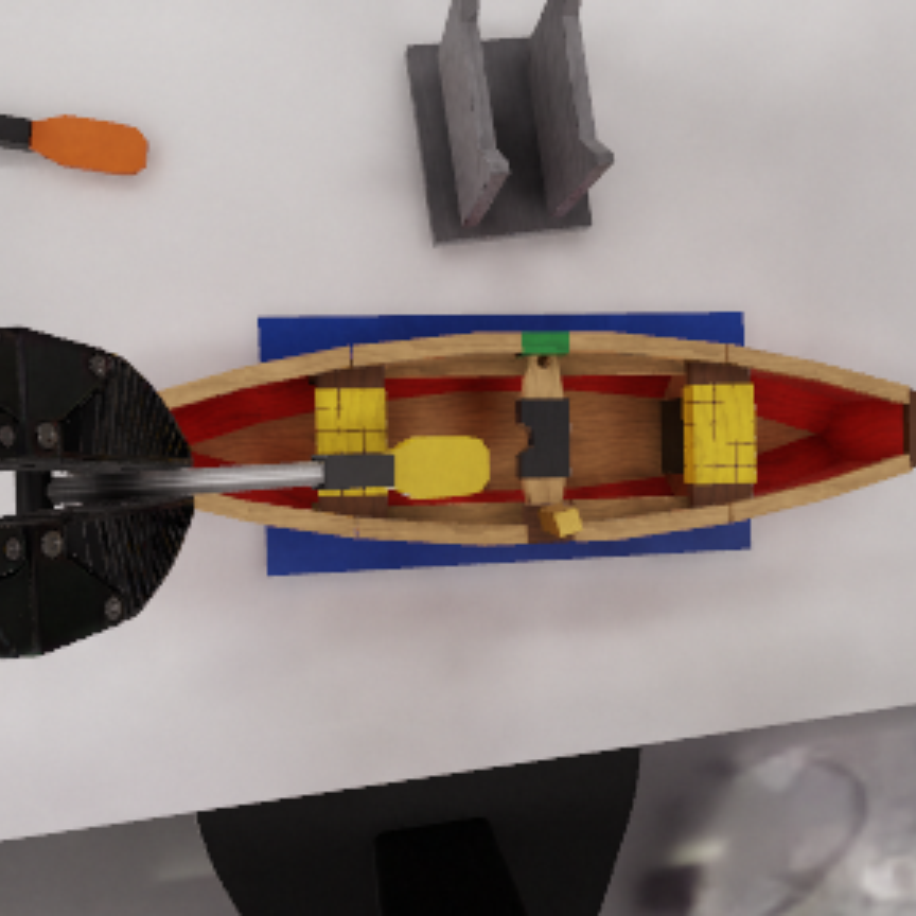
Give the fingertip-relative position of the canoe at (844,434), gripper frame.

It needs 11.2 inches right, 0.9 inches up and 7.4 inches forward.

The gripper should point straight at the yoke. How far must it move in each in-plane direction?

Translate 4.9 inches right and 0.5 inches up.

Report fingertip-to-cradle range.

Looks like 10.3 inches.

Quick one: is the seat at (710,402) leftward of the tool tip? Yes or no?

No

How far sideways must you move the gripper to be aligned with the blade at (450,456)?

Roughly 3.2 inches right.

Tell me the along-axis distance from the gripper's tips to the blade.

3.4 inches from the fingertips.

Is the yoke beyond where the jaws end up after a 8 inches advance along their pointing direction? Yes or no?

No

